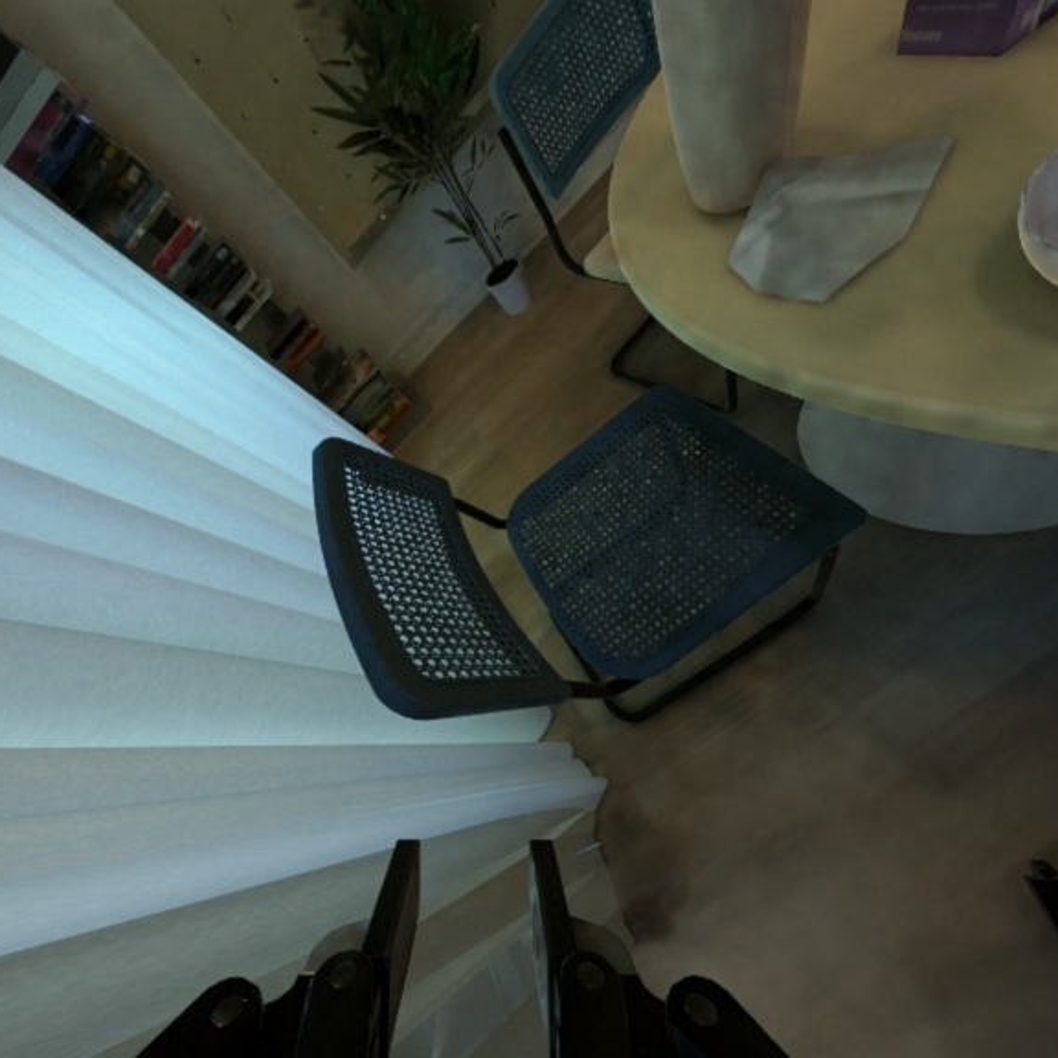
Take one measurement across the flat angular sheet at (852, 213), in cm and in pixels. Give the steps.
Physical size ≈ 15.0 cm
Endpoints: (765, 170), (901, 238)
Apparent size = √((901 - 765)² + (238 - 170)²) = 152 px
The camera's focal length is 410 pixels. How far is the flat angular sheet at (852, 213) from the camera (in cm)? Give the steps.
Depth = focal length × physical size / apparent size = 410 × 15.0 / 152 = 40.5 cm
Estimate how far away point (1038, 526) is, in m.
0.778
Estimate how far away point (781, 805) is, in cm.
82.3
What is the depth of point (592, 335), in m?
1.626
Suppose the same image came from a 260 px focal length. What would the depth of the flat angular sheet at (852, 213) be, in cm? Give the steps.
Depth = focal length × physical size / apparent size = 260 × 15.0 / 152 = 25.7 cm
